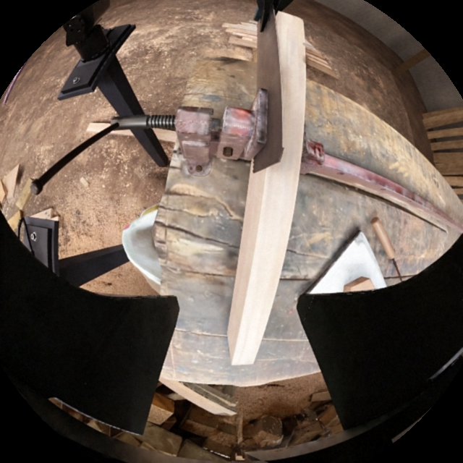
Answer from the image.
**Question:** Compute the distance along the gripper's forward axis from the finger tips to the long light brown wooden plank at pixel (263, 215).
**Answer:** I'd say 6.0 cm.

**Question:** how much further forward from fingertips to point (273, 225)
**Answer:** Roughly 6.0 cm ahead of the tips.

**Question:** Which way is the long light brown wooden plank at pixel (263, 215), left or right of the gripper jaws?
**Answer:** right

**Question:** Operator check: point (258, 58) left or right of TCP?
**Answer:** Right!

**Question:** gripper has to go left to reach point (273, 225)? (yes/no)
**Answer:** No.

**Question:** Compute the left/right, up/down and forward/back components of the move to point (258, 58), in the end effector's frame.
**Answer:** Go 3.1 cm to the right, 21.4 cm up and 16.2 cm forward.

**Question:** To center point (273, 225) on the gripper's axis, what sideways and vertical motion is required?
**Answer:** The alignment correction needed for point (273, 225) in the gripper frame is 3.0 cm to the right and 1.8 cm up.

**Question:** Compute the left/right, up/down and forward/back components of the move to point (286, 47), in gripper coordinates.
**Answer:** The hand-frame displacement from the fingertips to point (286, 47) is 4.6 cm to the right, 18.6 cm up and 8.5 cm forward.

